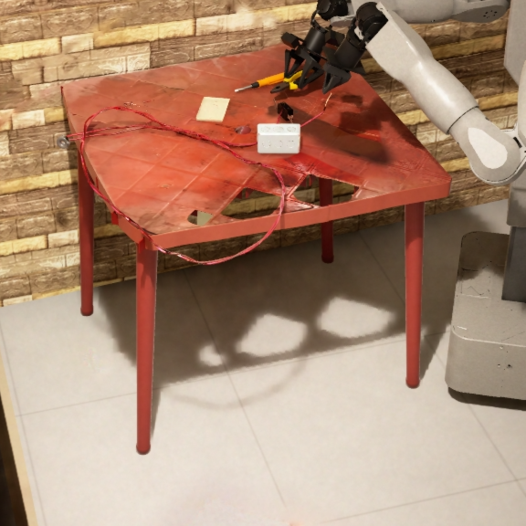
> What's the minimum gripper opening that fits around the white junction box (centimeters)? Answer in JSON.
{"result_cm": 7}
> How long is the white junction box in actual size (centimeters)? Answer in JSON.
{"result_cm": 10}
